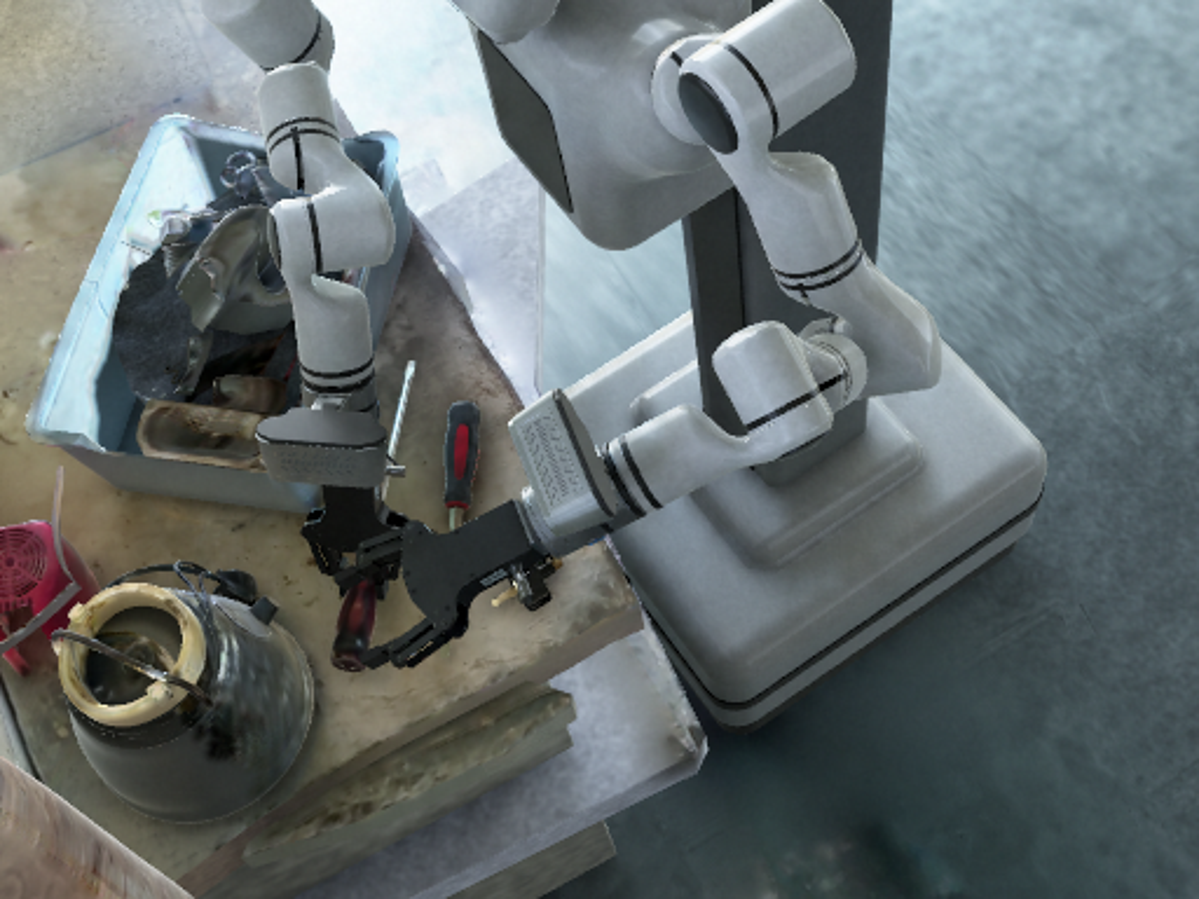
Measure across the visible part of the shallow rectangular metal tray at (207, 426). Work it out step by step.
Real size ≈ 5.5 cm
Edge pixels: (203, 465), (210, 405)
Apparent size = √((210 - 203)² + (465 - 405)²) = 60 px
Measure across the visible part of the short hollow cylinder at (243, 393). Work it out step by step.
Real size ≈ 6.1 cm
Edge pixels: (213, 391), (285, 396)
Apparent size = √((285 - 213)² + (396 - 391)²) = 72 px
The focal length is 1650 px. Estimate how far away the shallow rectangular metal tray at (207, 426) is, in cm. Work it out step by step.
Depth = focal length × real size / apparent size = 1650 × 5.5 / 60 = 151.2 cm
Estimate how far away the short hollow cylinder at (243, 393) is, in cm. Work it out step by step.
Depth = focal length × real size / apparent size = 1650 × 6.1 / 72 = 139.8 cm
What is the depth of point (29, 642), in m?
1.482
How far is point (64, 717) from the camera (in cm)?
144.4
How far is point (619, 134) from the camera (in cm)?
128.2
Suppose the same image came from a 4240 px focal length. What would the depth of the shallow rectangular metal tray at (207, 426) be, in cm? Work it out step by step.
Depth = focal length × real size / apparent size = 4240 × 5.5 / 60 = 388.7 cm
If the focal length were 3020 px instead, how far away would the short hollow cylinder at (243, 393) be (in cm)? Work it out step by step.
Depth = focal length × real size / apparent size = 3020 × 6.1 / 72 = 255.9 cm
